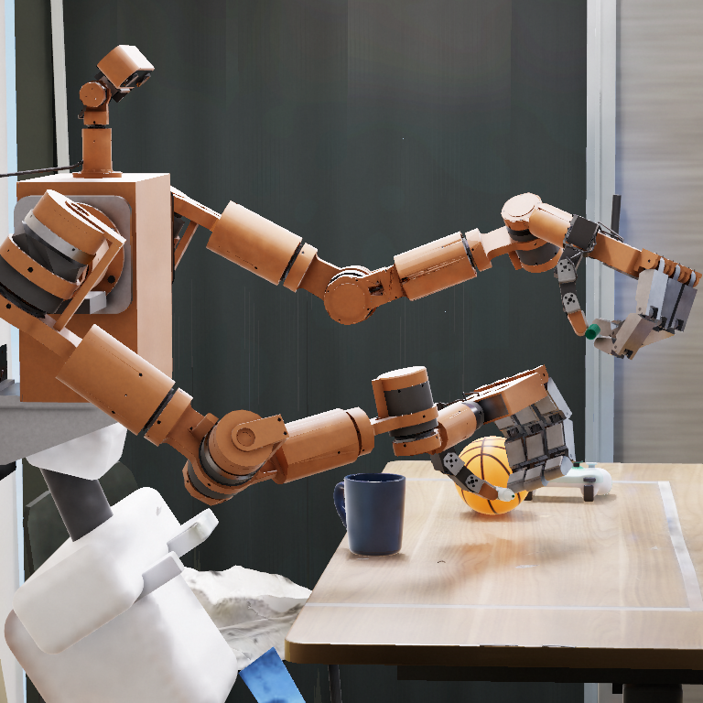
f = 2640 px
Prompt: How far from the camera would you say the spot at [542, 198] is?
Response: ~5.56 m.

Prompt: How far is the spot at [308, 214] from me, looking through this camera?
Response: ~5.61 m.

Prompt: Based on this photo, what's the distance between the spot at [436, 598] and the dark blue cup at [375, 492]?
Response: ~0.30 m.

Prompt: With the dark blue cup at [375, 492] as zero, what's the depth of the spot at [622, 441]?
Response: ~2.06 m.

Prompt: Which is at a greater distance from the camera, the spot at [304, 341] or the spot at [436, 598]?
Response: The spot at [304, 341].

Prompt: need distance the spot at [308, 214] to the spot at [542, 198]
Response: ~0.50 m.

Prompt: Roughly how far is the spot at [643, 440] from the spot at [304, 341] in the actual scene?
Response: ~0.75 m.

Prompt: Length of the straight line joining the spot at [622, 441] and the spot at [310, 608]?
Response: ~2.47 m.

